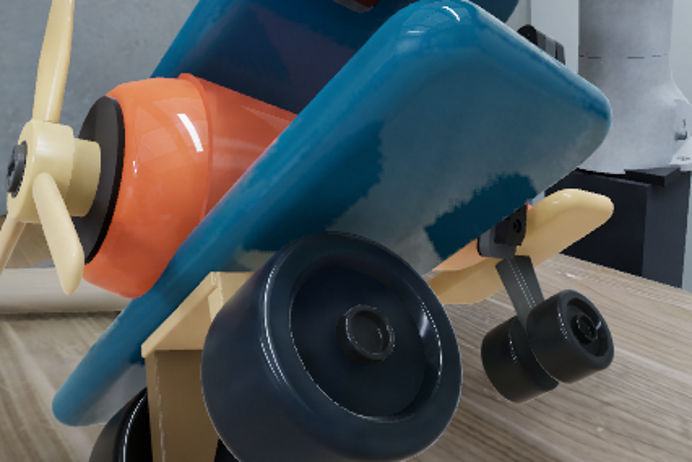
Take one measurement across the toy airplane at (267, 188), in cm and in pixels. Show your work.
Actual span ≈ 12.2 cm
Edge pixels: (61, 287), (548, 54)
Span in pixels = sqrt((548 - 61)^2 + (287 - 54)^2) = 540 px
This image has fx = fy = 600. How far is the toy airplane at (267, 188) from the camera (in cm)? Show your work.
Depth = focal length * actual span / span in pixels = 600 * 12.2 / 540 = 13.6 cm
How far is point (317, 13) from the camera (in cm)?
20.0
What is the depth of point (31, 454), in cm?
34.3
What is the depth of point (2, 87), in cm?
74.6
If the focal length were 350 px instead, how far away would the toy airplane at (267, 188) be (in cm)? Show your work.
Depth = focal length * actual span / span in pixels = 350 * 12.2 / 540 = 7.9 cm
